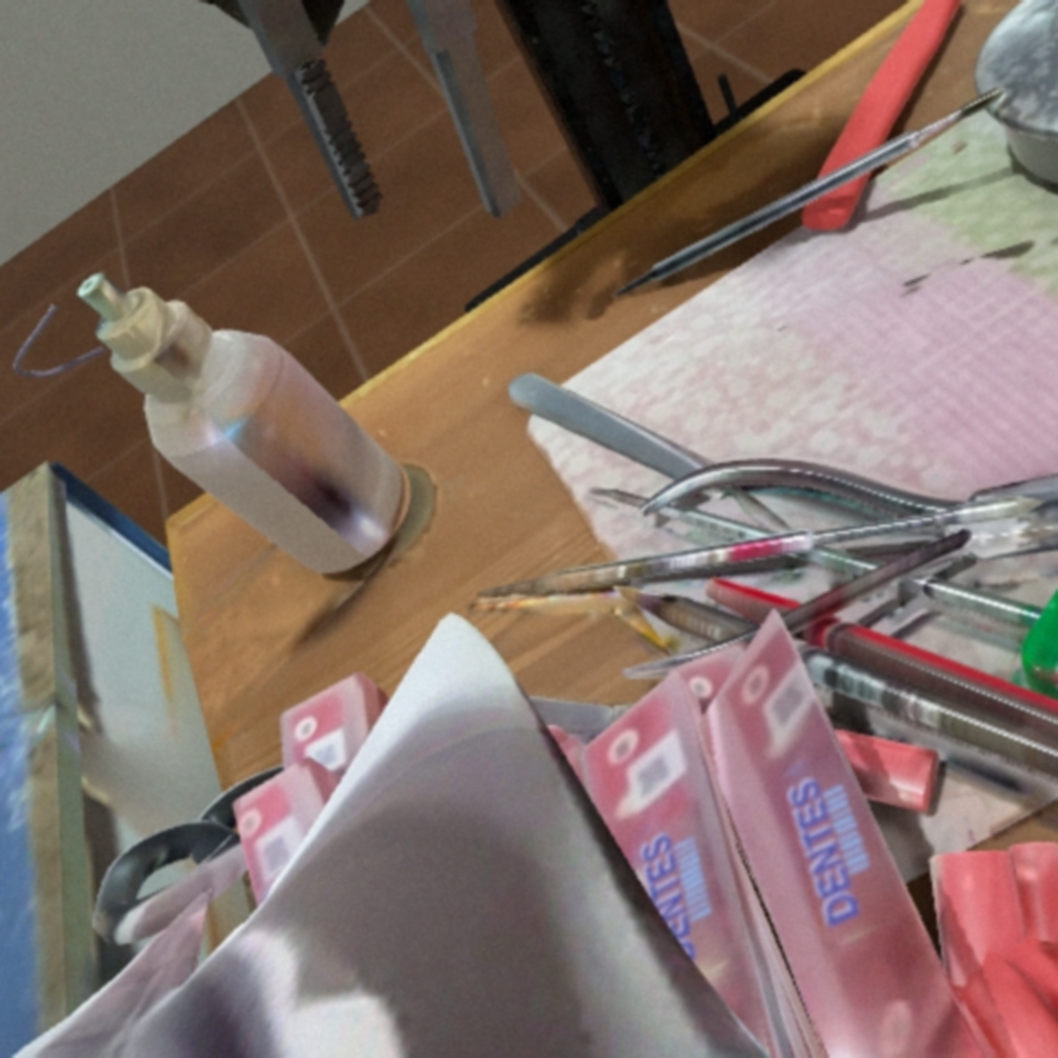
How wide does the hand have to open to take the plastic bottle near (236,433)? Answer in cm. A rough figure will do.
~5 cm
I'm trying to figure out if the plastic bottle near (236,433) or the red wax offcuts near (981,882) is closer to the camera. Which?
the red wax offcuts
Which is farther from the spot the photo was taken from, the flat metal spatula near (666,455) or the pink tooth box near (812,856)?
the flat metal spatula
